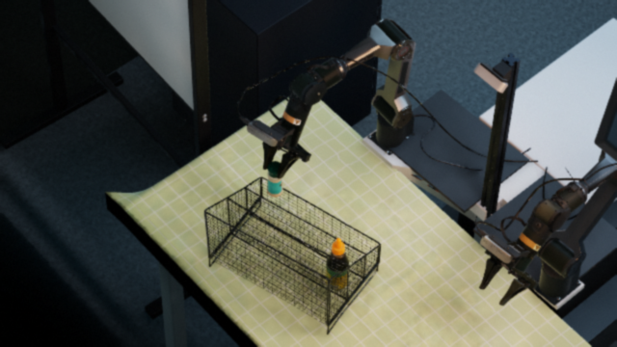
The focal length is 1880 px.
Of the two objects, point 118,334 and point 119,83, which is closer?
point 118,334

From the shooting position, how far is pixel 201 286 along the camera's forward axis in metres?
4.58

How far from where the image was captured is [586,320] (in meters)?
5.12

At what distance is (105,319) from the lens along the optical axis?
539.8 cm

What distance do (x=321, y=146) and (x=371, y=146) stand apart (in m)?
0.13

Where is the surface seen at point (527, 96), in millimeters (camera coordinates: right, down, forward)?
(576, -201, 4932)

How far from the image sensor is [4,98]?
588.4 centimetres

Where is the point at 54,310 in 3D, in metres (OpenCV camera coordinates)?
(-0.732, 0.396, 5.413)

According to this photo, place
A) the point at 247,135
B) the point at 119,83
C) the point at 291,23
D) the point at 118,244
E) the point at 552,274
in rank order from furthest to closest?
the point at 119,83 → the point at 118,244 → the point at 291,23 → the point at 247,135 → the point at 552,274

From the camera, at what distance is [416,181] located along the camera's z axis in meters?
4.82

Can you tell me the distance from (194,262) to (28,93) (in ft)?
4.91

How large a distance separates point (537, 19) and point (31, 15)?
1.65 m

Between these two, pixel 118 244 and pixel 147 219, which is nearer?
pixel 147 219

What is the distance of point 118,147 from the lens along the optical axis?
5.78 meters

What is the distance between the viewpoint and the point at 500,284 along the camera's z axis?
4588mm

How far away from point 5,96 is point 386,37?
1.82 metres

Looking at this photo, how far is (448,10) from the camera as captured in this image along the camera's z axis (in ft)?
20.14
